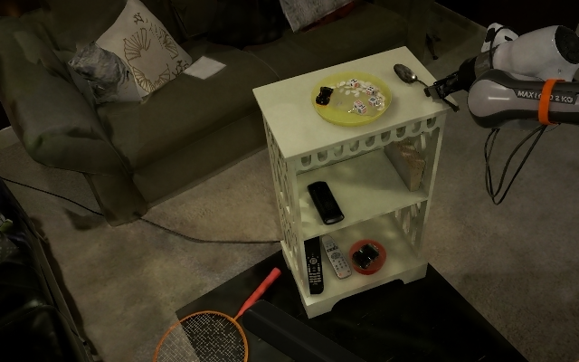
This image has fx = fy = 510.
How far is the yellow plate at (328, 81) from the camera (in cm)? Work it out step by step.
Real size ≈ 18.7 cm
Edges: (310, 99), (391, 99)
Size in pixels = 391 − 310 = 81 px
Distance from the camera = focal length × real size ÷ size in pixels = 510 × 18.7 ÷ 81 = 117.7 cm
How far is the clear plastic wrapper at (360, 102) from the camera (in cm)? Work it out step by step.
Real size ≈ 11.4 cm
Edges: (332, 95), (379, 108)
Size in pixels = √((379 − 332)² + (108 − 95)²) = 49 px
Distance from the camera = focal length × real size ÷ size in pixels = 510 × 11.4 ÷ 49 = 118.7 cm
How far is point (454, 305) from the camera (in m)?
1.62
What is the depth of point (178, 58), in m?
2.58
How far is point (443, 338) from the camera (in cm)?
155.4
